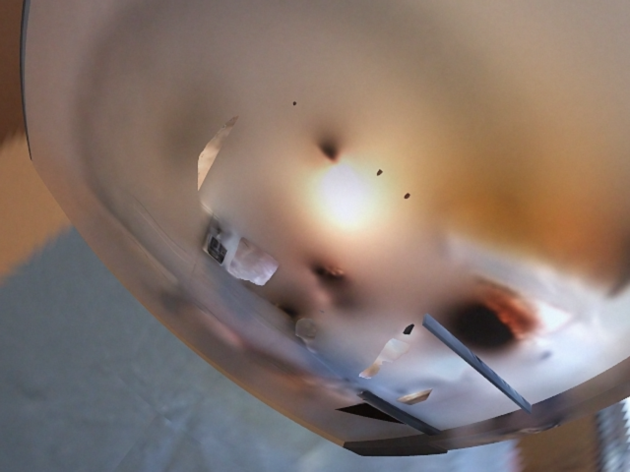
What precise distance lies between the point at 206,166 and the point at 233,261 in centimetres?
33.4

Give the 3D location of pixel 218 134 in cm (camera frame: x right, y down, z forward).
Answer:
(-25.9, -27.2, 68.0)

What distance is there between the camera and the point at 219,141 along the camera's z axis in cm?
69.1

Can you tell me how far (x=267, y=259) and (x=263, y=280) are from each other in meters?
0.106

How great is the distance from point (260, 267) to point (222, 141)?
415mm

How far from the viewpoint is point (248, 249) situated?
85.4 centimetres

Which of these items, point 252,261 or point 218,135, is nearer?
point 218,135

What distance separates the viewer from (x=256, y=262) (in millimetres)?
878

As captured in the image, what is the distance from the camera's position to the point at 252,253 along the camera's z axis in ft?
2.821

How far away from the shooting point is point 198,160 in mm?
755

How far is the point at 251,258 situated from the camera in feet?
2.876

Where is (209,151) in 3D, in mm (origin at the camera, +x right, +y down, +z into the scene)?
(-298, -237, 723)

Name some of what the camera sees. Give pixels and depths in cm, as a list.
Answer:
- white hanging bag (264, 265): 87.6 cm

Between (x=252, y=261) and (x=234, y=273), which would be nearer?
(x=252, y=261)

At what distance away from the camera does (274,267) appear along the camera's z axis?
0.865m

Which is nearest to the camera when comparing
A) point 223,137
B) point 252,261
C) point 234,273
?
point 223,137

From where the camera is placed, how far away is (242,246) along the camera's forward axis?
2.824 feet

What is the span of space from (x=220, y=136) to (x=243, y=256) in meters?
0.390
